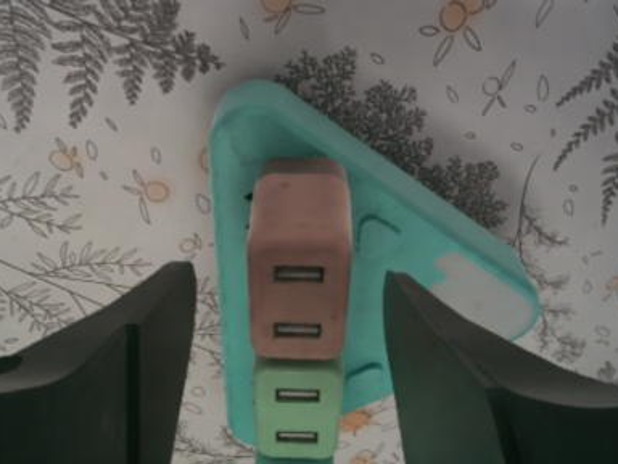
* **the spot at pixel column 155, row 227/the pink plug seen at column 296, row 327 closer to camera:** The pink plug seen at column 296, row 327
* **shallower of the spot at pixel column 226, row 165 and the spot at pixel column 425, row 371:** The spot at pixel column 425, row 371
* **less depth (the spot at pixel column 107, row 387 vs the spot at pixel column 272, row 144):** The spot at pixel column 107, row 387
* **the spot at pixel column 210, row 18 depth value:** 17.5 cm
